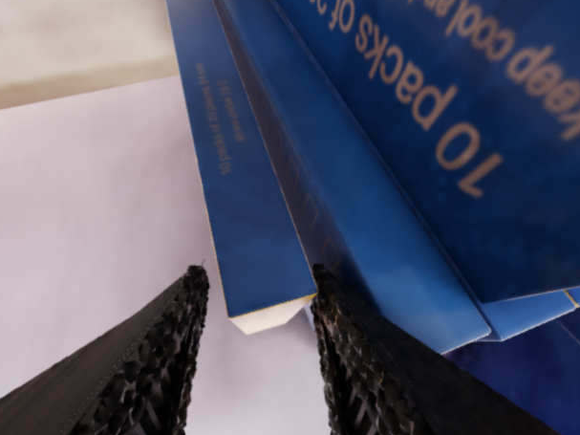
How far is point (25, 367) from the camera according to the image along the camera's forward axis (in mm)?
134

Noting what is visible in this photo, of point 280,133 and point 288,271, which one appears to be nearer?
point 288,271

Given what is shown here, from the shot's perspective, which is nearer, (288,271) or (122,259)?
(288,271)

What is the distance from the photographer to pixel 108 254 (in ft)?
0.551

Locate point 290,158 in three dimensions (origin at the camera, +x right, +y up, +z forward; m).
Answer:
(-0.001, 0.025, 0.107)

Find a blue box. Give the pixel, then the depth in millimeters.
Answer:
(528, 315), 78 millimeters

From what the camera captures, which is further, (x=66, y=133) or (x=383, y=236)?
(x=66, y=133)

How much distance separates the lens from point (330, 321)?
76 mm

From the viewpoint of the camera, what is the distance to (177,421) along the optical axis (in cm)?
6.6

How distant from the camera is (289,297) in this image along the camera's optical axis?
73 millimetres

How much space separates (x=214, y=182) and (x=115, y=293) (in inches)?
5.11

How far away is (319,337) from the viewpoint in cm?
9.1

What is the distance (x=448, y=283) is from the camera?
0.080 meters

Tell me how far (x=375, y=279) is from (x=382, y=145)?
1.88 inches

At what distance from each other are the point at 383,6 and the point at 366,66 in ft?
0.055

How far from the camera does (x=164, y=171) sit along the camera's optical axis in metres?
0.204

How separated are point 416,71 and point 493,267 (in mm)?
55

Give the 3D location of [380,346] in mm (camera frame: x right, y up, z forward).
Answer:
(17, -25, 53)
